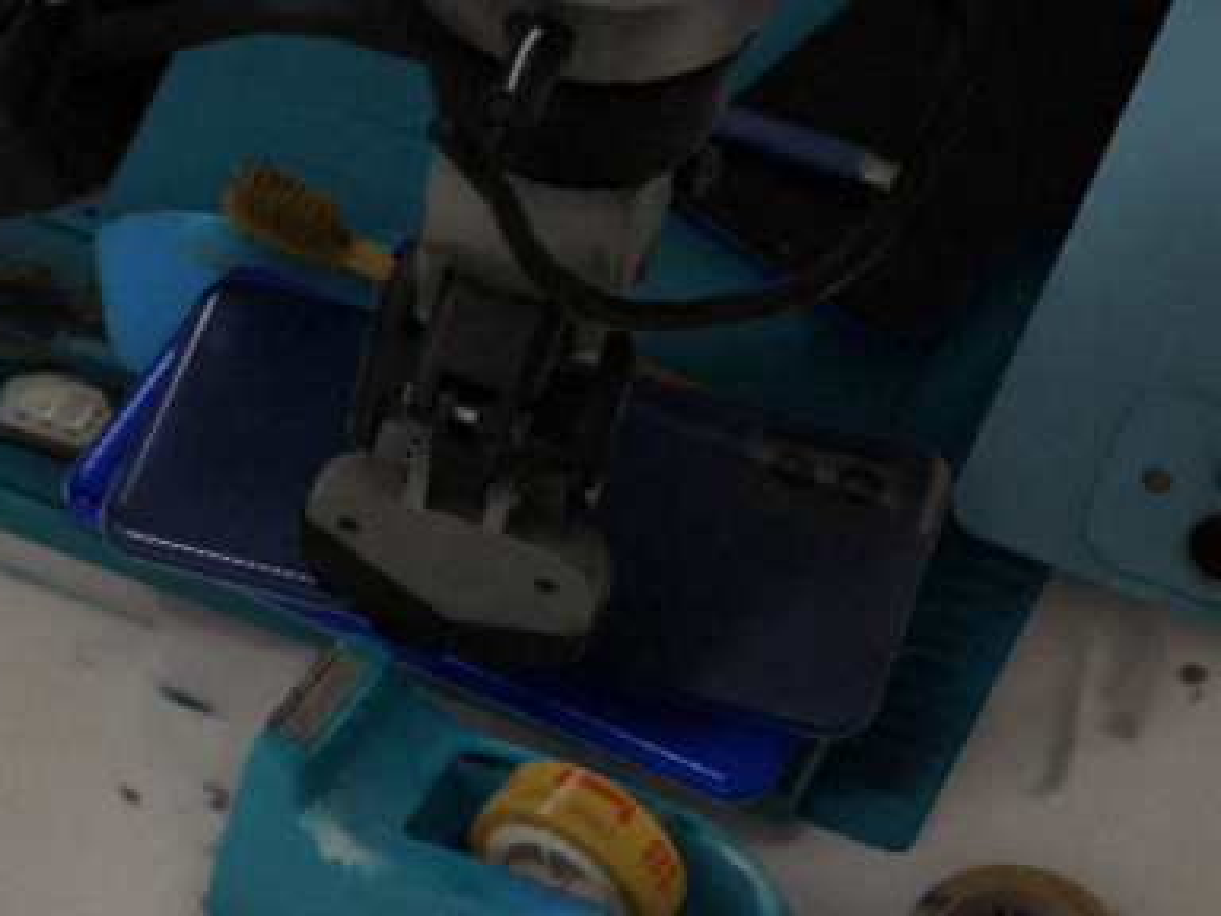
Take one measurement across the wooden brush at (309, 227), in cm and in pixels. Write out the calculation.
Actual size ≈ 1.6 cm
Endpoints: (292, 257), (330, 193)
Apparent size = sqrt((330 - 292)^2 + (257 - 193)^2) = 74 px
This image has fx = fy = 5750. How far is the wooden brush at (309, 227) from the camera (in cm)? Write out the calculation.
Distance from the camera = focal length * actual size / apparent size = 5750 * 1.6 / 74 = 124.3 cm
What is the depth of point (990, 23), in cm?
129.2
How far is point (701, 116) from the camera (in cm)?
105.8
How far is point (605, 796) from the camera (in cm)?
109.3
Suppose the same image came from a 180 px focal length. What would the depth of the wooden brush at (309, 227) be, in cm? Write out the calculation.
Distance from the camera = focal length * actual size / apparent size = 180 * 1.6 / 74 = 3.9 cm
